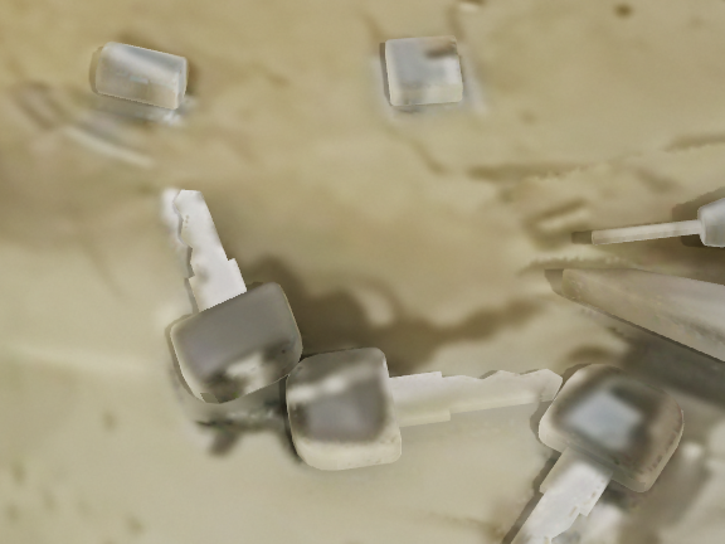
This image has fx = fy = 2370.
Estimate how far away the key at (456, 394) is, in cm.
36.1
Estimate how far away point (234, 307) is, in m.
0.367
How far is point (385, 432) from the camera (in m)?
0.356
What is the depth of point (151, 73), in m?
0.394
